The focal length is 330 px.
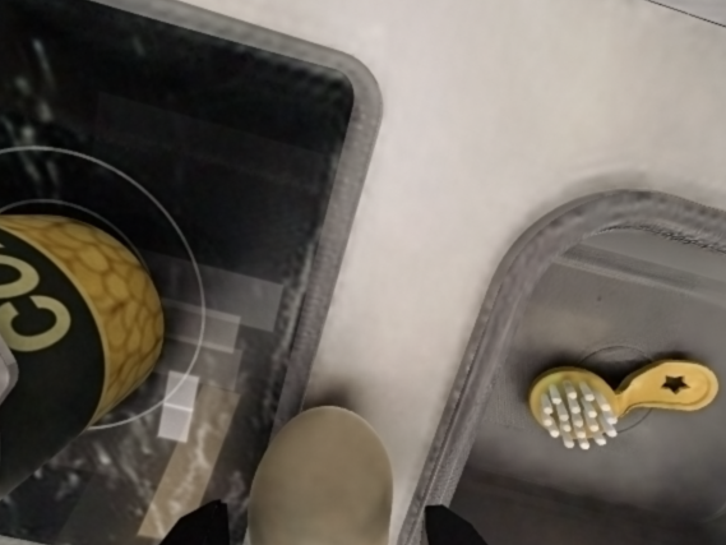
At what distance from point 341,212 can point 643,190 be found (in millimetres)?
91

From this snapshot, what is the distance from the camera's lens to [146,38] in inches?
3.52

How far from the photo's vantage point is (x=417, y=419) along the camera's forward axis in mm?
117

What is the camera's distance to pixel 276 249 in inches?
3.96

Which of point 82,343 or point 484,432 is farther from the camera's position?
point 484,432

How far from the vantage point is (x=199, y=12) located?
8.9 cm

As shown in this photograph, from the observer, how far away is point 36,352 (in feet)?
0.197

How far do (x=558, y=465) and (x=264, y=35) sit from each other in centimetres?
25.7

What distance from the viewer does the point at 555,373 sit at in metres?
0.178

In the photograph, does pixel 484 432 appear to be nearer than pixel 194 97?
No

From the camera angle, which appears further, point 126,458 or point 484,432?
point 484,432

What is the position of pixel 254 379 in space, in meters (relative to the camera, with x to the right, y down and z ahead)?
(-0.036, 0.036, 0.108)

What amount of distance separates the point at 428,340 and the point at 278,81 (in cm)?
9.1

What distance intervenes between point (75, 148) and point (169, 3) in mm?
48

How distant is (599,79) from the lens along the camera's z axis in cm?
10.0

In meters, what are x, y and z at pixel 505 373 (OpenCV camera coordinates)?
(0.081, 0.058, 0.189)

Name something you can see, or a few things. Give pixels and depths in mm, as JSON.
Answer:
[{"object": "yellow brush", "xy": [574, 411], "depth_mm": 164}]

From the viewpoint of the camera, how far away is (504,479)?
0.657 ft
